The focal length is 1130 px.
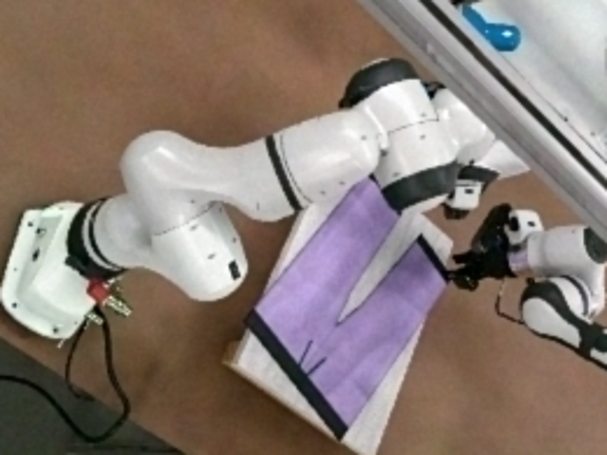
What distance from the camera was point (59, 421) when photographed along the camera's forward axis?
261.7 centimetres

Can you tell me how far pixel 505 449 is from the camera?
8.206ft

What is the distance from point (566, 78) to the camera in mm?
2816

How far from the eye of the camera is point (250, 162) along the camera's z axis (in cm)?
151.1

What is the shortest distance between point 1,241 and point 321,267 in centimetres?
59.3

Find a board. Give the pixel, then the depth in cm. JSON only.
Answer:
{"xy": [241, 355], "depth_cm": 196.8}

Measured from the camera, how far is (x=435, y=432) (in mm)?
2370

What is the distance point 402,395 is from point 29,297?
87.6cm

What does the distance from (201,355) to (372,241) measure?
16.14 inches

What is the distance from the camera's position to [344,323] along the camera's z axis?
2.121 meters

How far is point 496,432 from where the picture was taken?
8.164 feet

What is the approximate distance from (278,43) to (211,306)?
55.1 cm

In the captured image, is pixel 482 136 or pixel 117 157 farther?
pixel 117 157

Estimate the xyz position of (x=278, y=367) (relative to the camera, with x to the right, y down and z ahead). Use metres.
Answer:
(-0.043, 0.249, 2.016)

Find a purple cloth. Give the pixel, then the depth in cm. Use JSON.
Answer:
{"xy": [323, 369], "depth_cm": 207.5}

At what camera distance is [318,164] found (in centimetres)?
147.5

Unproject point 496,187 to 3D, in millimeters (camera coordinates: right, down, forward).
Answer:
(444, -92, 2590)
